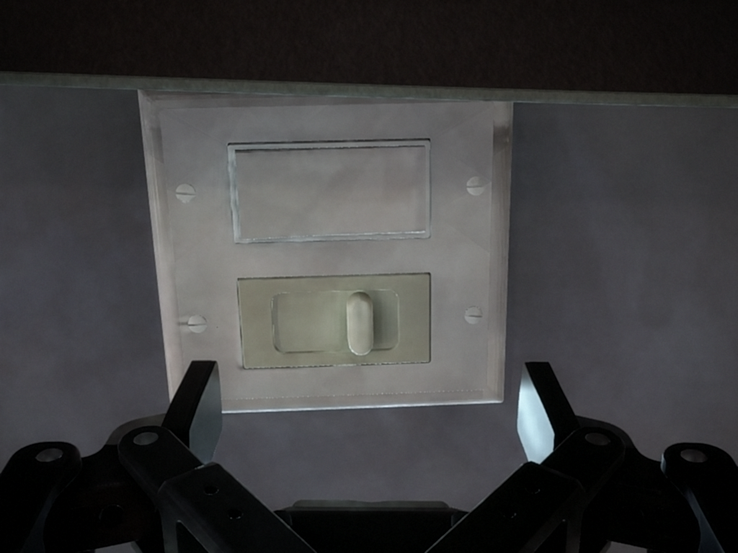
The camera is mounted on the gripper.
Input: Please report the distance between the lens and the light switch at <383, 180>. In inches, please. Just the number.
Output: 9.9
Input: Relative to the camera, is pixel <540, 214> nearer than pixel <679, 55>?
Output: No
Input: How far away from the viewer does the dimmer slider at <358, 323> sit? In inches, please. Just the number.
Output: 10.2
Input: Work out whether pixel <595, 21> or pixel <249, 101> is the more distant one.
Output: pixel <249, 101>
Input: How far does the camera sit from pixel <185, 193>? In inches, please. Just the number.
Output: 9.9
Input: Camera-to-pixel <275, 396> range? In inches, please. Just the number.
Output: 10.8
